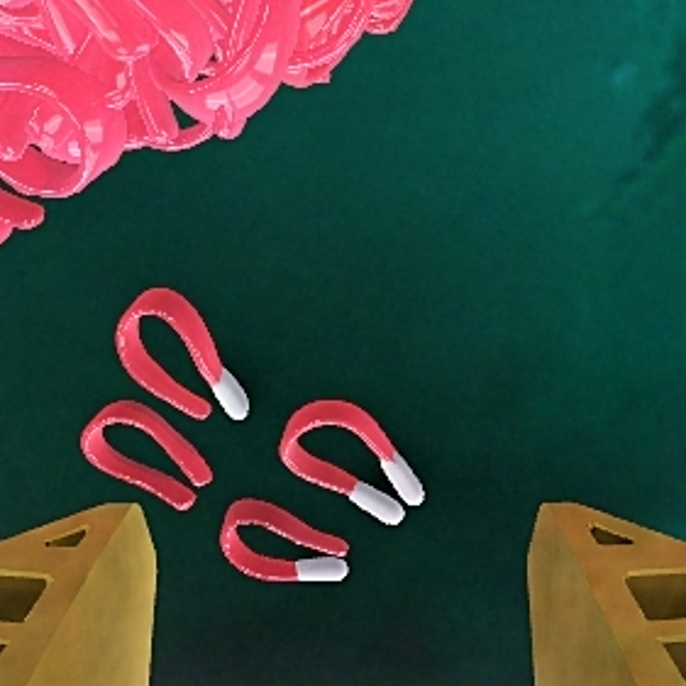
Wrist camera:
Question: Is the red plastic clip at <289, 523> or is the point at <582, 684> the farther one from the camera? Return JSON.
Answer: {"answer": "red plastic clip at <289, 523>"}

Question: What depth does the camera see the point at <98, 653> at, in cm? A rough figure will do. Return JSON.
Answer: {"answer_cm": 7}

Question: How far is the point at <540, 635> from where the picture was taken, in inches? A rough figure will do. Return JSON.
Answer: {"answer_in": 3}

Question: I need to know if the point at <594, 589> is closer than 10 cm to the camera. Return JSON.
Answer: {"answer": true}

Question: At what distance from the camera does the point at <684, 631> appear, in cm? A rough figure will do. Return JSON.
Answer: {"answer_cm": 6}

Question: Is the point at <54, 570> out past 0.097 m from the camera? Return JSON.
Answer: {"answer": false}

